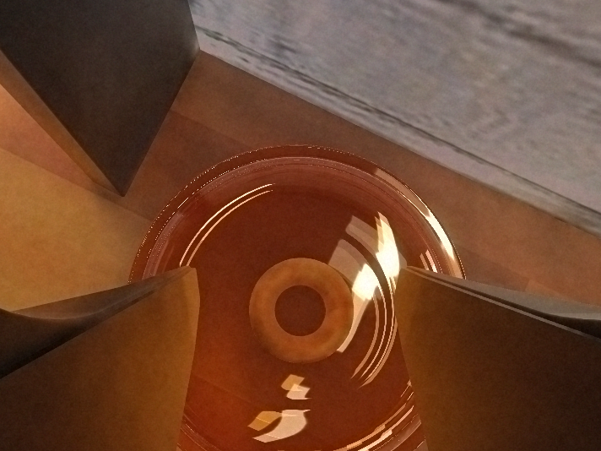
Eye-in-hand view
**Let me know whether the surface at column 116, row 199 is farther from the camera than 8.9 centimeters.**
Yes

